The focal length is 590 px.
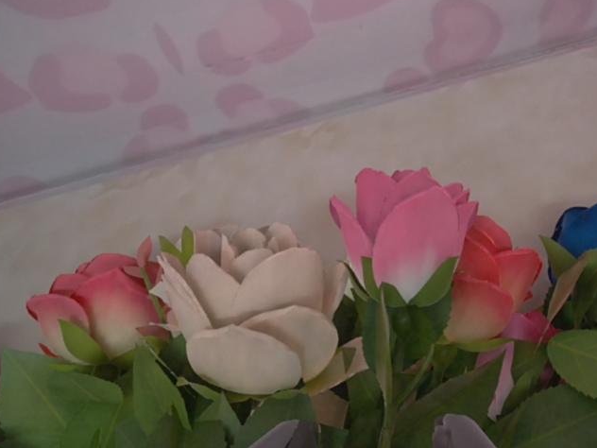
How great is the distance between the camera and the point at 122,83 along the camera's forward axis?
41.7cm

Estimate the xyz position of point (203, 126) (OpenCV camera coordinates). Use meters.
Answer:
(-0.065, -0.070, 0.445)

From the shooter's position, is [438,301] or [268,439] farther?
[438,301]

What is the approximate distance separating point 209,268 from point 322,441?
0.077 meters

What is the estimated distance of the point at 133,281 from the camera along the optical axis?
10.95 inches

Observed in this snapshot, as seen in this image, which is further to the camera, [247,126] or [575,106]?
[247,126]

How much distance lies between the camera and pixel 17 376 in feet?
0.917

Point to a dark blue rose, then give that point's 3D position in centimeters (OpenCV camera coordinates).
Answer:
[593, 284], at (10.8, 2.2, 20.3)

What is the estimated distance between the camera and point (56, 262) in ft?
1.273

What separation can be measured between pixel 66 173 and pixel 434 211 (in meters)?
0.350

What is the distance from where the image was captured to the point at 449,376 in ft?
0.760

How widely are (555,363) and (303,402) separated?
0.093 metres

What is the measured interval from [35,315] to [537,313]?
0.729 ft

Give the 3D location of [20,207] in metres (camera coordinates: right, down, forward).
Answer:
(-0.177, -0.011, 0.432)

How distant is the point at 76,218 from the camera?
1.340ft

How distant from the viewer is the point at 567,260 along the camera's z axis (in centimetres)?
23.0

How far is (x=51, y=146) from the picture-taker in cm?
44.8
